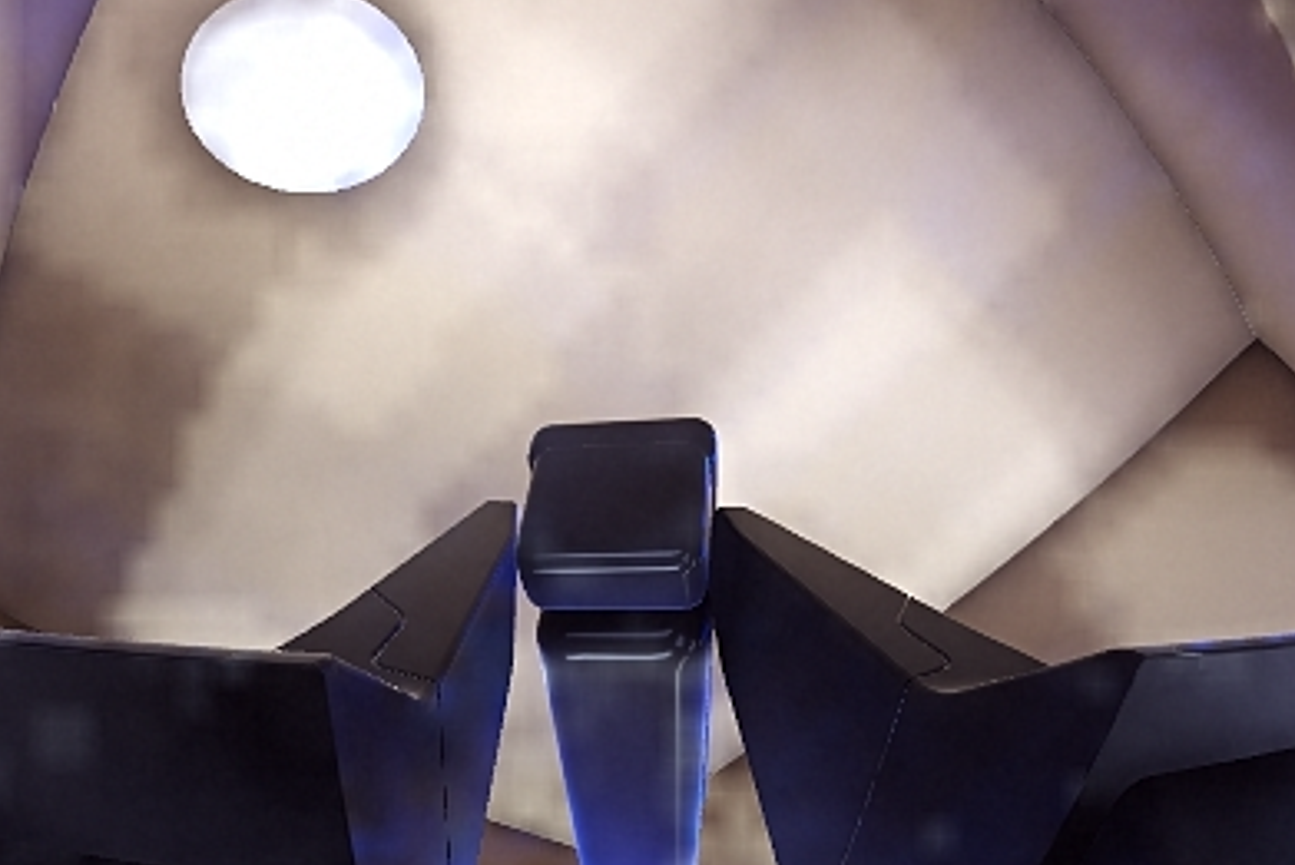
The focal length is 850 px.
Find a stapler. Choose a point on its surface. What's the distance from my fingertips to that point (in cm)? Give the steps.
Where the fingertips would meet: pixel (598, 542), depth ≈ 11.1 cm
Stapler: pixel (650, 694), depth ≈ 10.5 cm
Ahead = object depth - fingertip depth = 10.5 - 11.1 = -0.6 cm
Right of the fingertips ≈ 0.6 cm
Down from the fingertips ≈ 1.9 cm
Straight-line distance = √(ahead² + right² + down²) = √((-0.6)² + 0.6² + 1.9²) = 2.1 cm
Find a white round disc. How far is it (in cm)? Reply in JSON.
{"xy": [356, 104], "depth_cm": 16.0}
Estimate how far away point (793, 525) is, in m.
0.27
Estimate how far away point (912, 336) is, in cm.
22.3
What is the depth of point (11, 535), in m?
0.27
